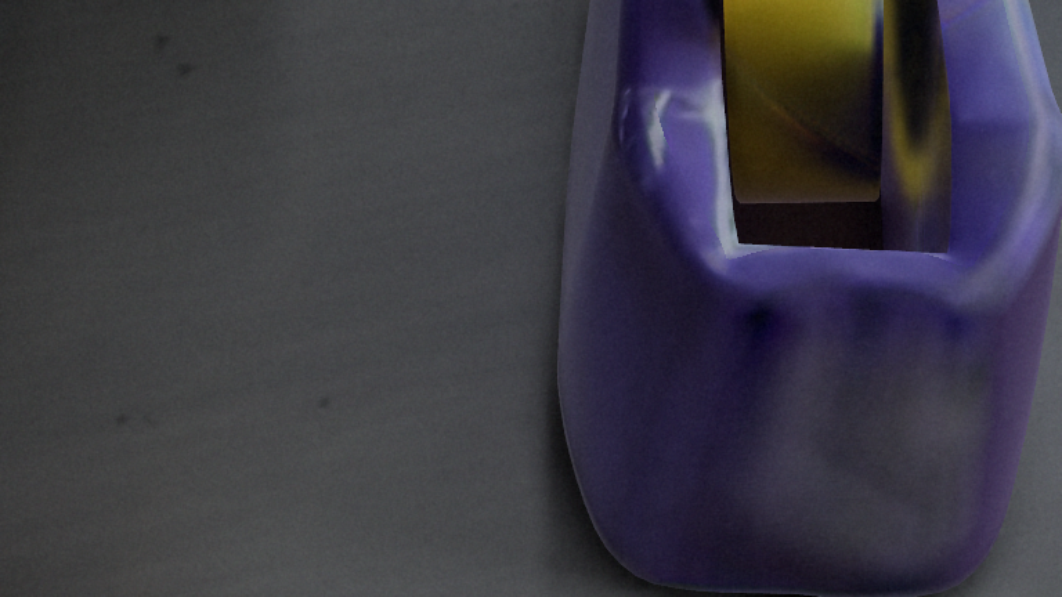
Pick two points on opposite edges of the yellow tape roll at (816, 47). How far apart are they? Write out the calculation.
Real size ≈ 2.3 cm
Opposite edges: (727, 101), (881, 101)
Size in the image = 881 − 727 = 154 px
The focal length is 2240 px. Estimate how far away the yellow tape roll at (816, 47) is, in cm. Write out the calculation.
Distance from the camera = focal length × real size ÷ size in the image = 2240 × 2.3 ÷ 154 = 33.5 cm
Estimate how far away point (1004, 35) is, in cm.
33.7
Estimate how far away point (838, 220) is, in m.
0.413
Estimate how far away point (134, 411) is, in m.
0.421
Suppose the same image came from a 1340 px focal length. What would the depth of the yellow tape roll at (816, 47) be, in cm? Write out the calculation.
Distance from the camera = focal length × real size ÷ size in the image = 1340 × 2.3 ÷ 154 = 20.0 cm
